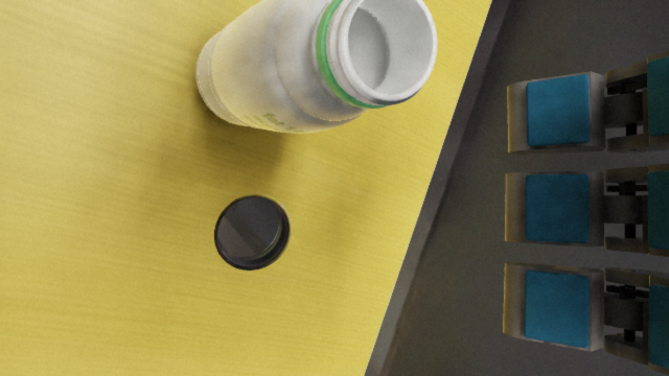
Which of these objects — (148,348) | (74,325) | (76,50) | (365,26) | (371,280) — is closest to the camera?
(365,26)

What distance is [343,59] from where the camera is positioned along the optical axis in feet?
0.416

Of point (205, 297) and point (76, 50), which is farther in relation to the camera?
point (205, 297)

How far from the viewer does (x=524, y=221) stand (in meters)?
0.145

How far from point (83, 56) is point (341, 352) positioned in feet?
1.009

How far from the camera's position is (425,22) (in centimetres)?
13.8

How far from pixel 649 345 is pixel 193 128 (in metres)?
0.272

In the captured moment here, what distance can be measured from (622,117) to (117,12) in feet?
0.907

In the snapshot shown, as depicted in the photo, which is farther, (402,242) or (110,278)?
(402,242)

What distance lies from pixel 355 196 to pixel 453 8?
187mm

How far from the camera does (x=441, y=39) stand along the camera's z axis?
0.374 metres

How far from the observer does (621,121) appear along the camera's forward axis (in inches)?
5.36

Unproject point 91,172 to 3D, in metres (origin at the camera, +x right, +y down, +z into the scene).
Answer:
(-0.157, -0.010, 0.275)

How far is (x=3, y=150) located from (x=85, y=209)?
5.5 cm

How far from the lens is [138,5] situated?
0.270 meters

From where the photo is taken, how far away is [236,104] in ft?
0.690

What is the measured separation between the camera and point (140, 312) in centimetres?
30.4

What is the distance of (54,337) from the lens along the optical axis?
0.927 ft

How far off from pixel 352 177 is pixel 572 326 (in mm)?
240

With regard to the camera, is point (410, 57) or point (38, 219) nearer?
point (410, 57)

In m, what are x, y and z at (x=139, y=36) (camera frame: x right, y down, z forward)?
(-0.125, -0.098, 0.273)

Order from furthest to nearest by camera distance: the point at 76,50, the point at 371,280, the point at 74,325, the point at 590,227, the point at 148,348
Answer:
the point at 371,280, the point at 148,348, the point at 74,325, the point at 76,50, the point at 590,227

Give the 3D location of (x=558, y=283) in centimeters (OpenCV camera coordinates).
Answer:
(7.2, 3.1, 13.6)
